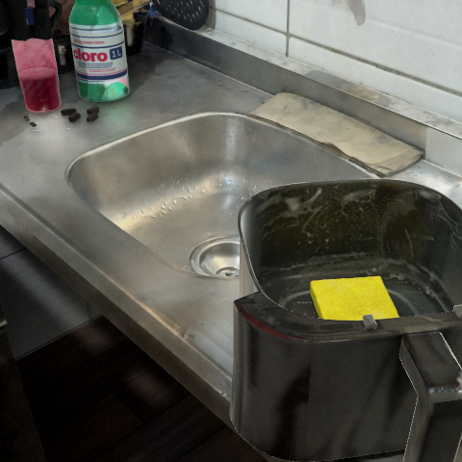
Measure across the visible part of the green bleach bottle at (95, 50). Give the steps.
True size: about 8.6 cm
Opposite edges: (73, 53), (124, 47)
Size in the image = sqrt((124 - 73)^2 + (53 - 47)^2) = 51 px
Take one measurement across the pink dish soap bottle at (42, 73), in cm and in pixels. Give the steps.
True size: about 6.3 cm
Opposite edges: (18, 77), (57, 71)
Size in the image = sqrt((57 - 18)^2 + (77 - 71)^2) = 39 px
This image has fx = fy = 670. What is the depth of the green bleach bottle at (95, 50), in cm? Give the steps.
Distance = focal length * true size / size in the image = 670 * 8.6 / 51 = 113.0 cm
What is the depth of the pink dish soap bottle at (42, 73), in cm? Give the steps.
Distance = focal length * true size / size in the image = 670 * 6.3 / 39 = 108.2 cm
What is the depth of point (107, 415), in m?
1.771
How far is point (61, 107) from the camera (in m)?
1.161
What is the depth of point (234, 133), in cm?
117.7
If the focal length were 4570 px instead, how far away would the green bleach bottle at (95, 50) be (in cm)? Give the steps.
Distance = focal length * true size / size in the image = 4570 * 8.6 / 51 = 770.6 cm
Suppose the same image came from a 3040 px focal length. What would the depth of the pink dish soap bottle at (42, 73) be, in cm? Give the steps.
Distance = focal length * true size / size in the image = 3040 * 6.3 / 39 = 491.1 cm
